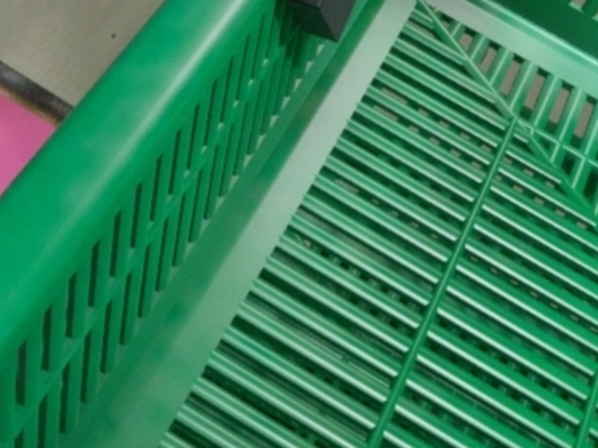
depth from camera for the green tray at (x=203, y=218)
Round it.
Along the camera's viewing axis, the green tray at (x=203, y=218) is 9 inches out.
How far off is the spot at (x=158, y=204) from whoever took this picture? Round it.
The spot at (x=158, y=204) appears at a camera distance of 8 inches.
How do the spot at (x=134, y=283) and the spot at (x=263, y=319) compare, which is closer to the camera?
Of the spot at (x=134, y=283) and the spot at (x=263, y=319), nearest the camera position is the spot at (x=134, y=283).
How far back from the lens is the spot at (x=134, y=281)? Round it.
Seen from the camera, the spot at (x=134, y=281) lies at a depth of 8 inches.
